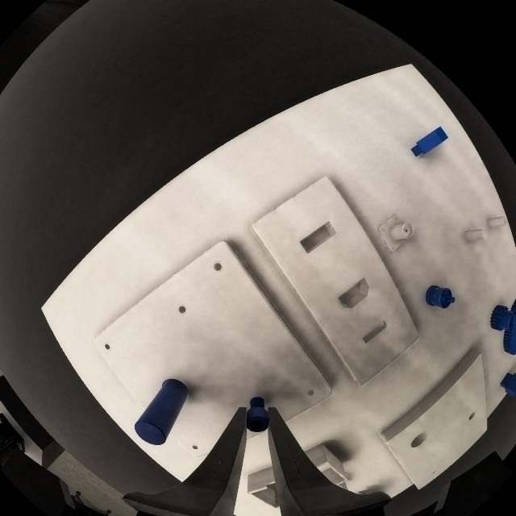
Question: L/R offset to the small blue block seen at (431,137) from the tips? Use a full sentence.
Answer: The TCP must translate sideways to align with the small blue block seen at (431,137), by 0.110 meters to the right.

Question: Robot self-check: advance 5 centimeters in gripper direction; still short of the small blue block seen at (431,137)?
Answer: No.

